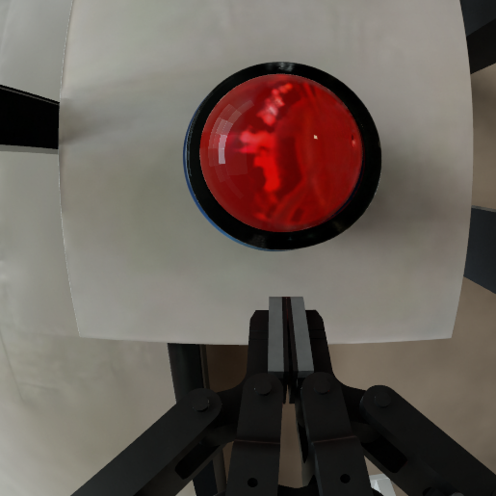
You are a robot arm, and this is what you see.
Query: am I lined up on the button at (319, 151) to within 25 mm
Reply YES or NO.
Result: NO.
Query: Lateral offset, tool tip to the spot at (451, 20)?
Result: Right by 170 mm.
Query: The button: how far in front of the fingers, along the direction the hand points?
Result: 49 mm.
